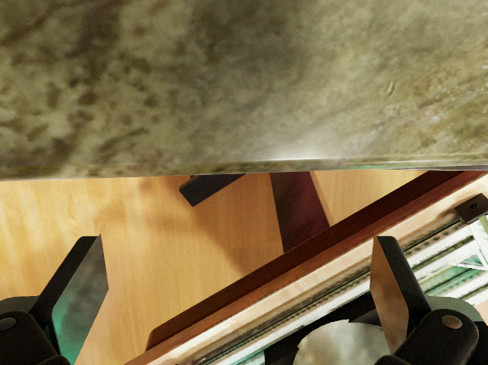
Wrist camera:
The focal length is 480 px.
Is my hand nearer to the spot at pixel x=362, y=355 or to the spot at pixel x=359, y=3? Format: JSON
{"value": "spot at pixel x=359, y=3"}
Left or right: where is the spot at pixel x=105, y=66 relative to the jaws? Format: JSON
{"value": "left"}
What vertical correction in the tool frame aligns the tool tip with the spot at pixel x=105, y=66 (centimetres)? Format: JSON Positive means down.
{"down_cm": -1.6}
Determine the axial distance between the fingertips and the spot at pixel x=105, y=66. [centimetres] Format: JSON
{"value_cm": 22.4}
